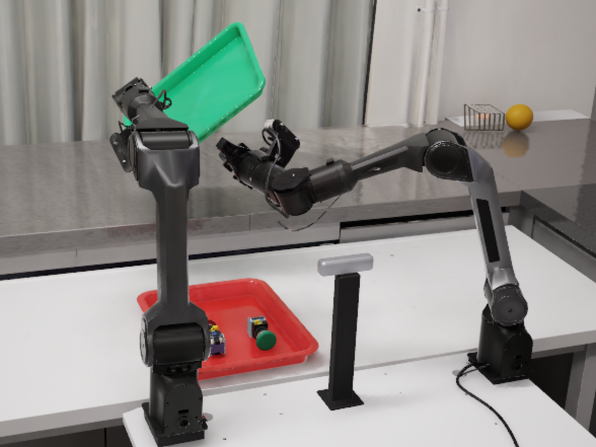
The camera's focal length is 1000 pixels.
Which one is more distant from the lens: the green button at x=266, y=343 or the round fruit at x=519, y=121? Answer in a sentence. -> Ranking the green button at x=266, y=343 and the round fruit at x=519, y=121 by depth, the farther comes out as the round fruit.
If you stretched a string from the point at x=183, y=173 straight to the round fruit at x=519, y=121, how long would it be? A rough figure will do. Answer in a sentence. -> The Euclidean distance from the point at x=183, y=173 to the round fruit at x=519, y=121 measures 1.6 m.
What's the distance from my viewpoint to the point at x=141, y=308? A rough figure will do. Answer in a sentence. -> From the lens, the point at x=141, y=308 is about 1.8 m away.
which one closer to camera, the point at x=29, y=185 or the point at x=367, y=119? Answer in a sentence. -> Checking the point at x=29, y=185 against the point at x=367, y=119, the one with less depth is the point at x=29, y=185.
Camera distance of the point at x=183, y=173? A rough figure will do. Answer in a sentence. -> Along the camera's viewing axis, the point at x=183, y=173 is 1.4 m out.
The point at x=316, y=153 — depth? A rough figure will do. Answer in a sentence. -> The camera sees the point at x=316, y=153 at a depth of 2.5 m.
